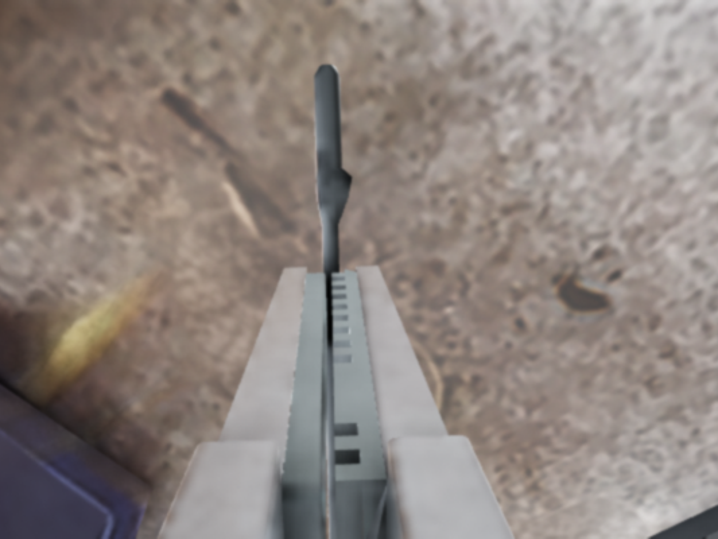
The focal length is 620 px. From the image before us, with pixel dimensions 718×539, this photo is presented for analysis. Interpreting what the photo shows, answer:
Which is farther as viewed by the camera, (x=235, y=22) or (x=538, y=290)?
(x=538, y=290)

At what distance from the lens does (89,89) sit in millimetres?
260

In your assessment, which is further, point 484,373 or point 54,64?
point 484,373

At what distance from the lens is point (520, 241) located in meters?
0.291

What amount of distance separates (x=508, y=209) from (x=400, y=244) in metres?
0.052

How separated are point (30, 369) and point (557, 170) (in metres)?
0.282

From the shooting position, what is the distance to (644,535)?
0.374 m

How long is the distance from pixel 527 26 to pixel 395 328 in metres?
0.216

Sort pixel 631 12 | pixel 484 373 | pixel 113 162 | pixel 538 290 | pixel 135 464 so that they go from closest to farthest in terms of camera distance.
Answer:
pixel 631 12 → pixel 113 162 → pixel 538 290 → pixel 484 373 → pixel 135 464

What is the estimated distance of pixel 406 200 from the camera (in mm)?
282

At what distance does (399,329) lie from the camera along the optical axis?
7.3cm

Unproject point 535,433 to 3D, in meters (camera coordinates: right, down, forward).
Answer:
(0.097, 0.090, 0.340)

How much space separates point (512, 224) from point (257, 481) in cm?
26.2

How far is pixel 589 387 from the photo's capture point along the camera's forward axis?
0.327 metres

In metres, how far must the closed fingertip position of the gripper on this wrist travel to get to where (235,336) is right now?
0.223

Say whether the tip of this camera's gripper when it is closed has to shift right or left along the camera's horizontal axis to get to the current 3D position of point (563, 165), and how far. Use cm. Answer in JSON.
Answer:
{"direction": "right", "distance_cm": 9.5}

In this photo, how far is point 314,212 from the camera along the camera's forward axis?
28.4 cm

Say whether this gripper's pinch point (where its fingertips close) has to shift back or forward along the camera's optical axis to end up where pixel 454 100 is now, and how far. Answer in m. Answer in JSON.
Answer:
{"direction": "forward", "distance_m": 0.164}

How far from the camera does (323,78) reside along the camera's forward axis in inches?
3.77

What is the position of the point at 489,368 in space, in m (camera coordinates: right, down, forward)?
(0.068, 0.051, 0.322)

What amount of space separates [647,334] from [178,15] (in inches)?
10.44

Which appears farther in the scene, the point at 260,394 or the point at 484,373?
the point at 484,373

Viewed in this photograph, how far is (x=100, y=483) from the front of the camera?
33.2 cm

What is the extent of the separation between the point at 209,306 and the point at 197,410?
0.214ft

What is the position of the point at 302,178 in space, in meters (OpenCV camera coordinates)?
(-0.026, -0.041, 0.278)

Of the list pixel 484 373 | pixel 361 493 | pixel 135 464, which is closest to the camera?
pixel 361 493

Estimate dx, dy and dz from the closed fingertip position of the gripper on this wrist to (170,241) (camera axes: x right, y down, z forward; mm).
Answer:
(-85, -19, 191)
